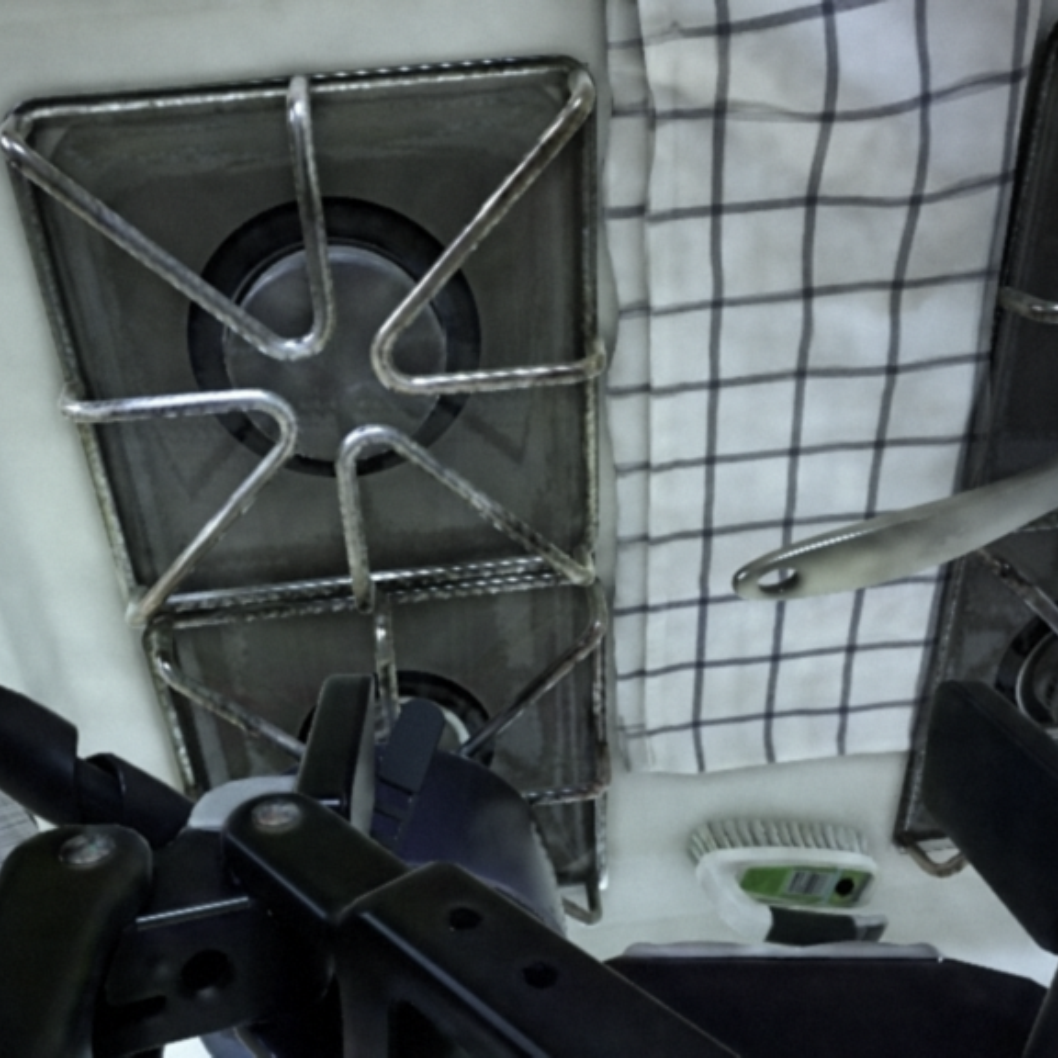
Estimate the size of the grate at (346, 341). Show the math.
Actual size ~ 22.0 cm
Opposite edges: (60, 365), (598, 321)
Size in pixels = sqrt((598 - 60)**2 + (365 - 321)**2) = 540 px
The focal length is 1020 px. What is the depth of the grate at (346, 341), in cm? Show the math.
Distance = focal length * actual size / size in pixels = 1020 * 22.0 / 540 = 41.6 cm
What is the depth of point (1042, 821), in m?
0.127
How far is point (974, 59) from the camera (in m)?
0.374
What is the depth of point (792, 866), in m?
0.557
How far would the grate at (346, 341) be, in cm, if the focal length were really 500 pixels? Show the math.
Distance = focal length * actual size / size in pixels = 500 * 22.0 / 540 = 20.4 cm
